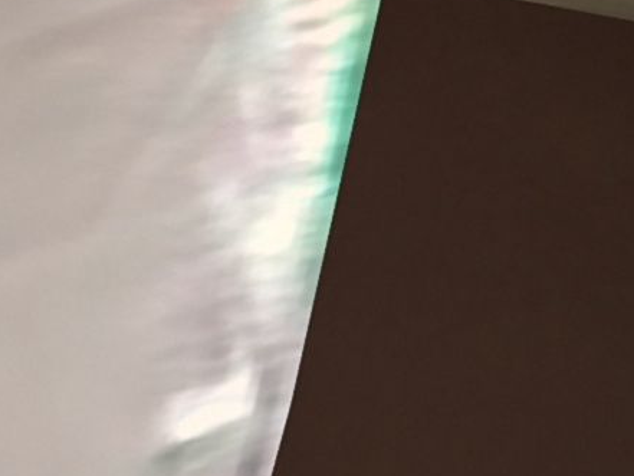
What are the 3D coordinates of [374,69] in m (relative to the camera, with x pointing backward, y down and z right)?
(-1.650, -0.054, 0.019)

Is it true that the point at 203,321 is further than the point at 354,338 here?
No

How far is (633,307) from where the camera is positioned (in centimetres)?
159.7

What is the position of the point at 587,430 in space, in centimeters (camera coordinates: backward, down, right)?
(-156.0, 5.9, 8.2)

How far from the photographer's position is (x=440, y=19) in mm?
1670

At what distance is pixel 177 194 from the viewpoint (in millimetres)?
1521

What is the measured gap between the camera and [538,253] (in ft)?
5.270

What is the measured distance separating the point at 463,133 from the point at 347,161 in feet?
0.136

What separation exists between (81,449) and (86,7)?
19.5 cm

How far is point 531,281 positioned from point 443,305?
0.102ft

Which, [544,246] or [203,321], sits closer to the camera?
[203,321]

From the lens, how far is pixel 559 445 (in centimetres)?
155.5

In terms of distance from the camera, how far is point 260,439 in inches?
56.25

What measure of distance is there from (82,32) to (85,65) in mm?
16

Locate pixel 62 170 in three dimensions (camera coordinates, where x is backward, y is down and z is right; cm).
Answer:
(-155.3, -2.0, -7.7)

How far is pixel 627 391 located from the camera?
157.3cm

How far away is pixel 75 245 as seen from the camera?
152.6 cm

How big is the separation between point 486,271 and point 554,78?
90 millimetres

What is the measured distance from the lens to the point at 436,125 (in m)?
1.637
